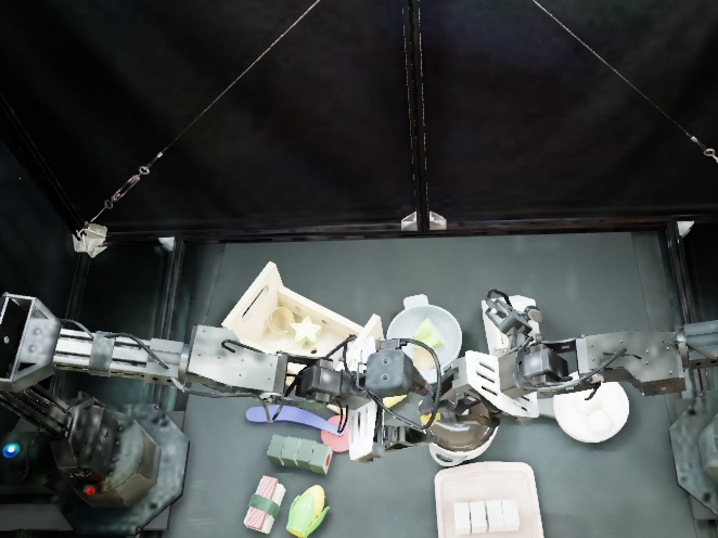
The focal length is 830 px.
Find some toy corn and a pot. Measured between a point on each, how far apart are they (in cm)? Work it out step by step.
Toy corn: pixel (298, 520), depth ≈ 119.6 cm
Pot: pixel (456, 460), depth ≈ 122.2 cm
Offset across the image ≈ 24.2 cm
Depth offset = 122.2 - 119.6 = 2.6 cm
Straight-line distance = √(offset across the image² + depth offset²) = √(24.2² + 2.6²) = 24.3 cm
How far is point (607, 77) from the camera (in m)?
1.16
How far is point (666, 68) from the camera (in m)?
1.15
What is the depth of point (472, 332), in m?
1.37
